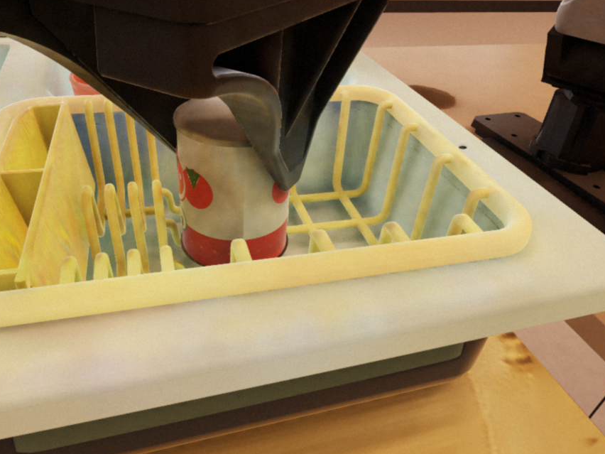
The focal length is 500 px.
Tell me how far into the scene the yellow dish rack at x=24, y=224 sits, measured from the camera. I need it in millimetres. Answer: 176 mm
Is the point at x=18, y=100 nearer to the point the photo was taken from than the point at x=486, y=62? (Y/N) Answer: Y
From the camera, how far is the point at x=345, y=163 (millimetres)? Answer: 278 mm
